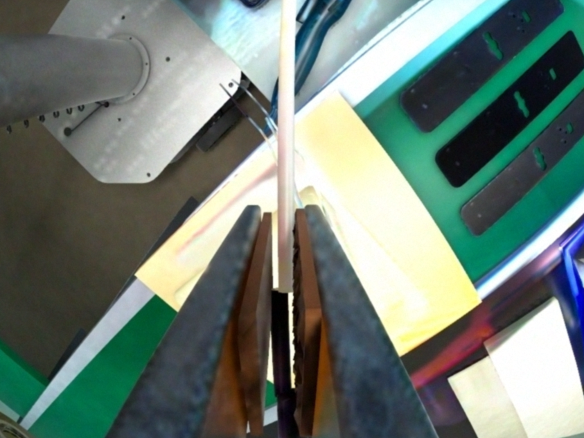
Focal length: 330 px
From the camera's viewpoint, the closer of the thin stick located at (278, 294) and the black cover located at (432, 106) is the thin stick.
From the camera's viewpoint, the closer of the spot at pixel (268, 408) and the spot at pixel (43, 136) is the spot at pixel (268, 408).
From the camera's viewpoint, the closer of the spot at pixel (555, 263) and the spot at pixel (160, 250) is the spot at pixel (160, 250).
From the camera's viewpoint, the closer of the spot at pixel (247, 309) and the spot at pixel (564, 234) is the spot at pixel (247, 309).
